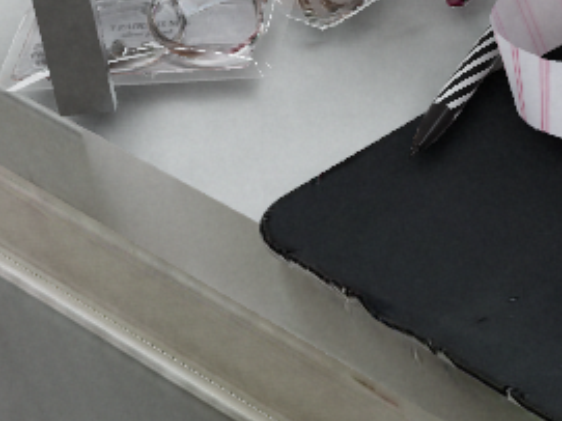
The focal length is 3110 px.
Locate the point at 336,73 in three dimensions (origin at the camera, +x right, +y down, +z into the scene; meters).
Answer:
(0.015, -0.037, 0.835)

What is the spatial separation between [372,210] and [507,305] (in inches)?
2.21

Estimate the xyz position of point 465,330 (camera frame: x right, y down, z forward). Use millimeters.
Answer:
(43, 28, 723)

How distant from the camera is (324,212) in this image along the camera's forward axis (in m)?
0.77

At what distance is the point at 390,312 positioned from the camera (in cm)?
73.4

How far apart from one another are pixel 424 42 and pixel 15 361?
0.18m

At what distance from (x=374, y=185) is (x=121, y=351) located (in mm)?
132

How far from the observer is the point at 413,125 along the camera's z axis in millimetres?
800

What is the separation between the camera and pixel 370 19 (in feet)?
2.81

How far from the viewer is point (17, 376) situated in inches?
37.34

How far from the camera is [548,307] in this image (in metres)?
0.72

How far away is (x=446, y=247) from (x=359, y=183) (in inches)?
1.53

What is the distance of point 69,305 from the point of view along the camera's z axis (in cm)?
90.8

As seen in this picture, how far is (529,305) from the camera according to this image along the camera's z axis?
0.73 metres

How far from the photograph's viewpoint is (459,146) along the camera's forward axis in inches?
31.05

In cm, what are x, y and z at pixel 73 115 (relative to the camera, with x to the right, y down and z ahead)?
(-5.5, -2.5, 83.0)
